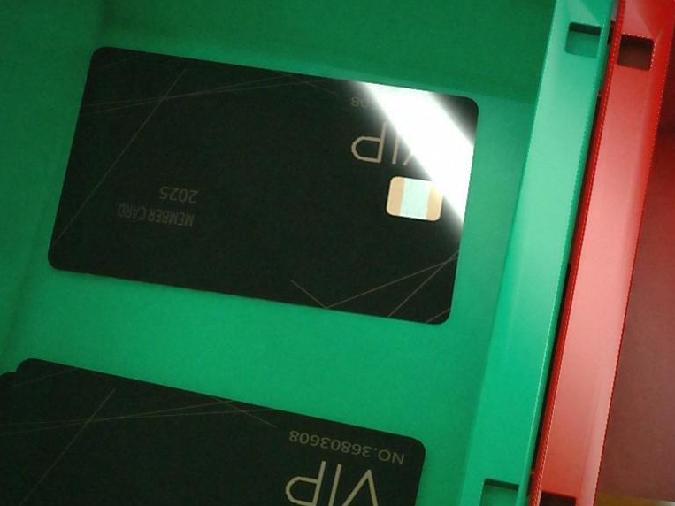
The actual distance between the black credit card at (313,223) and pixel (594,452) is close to twelve centimetres.
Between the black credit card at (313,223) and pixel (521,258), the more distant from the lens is the black credit card at (313,223).
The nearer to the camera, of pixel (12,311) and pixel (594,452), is pixel (594,452).
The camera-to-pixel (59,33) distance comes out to forty-six centimetres.
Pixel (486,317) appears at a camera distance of forty-six centimetres.
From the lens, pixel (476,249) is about forty-seven centimetres away.
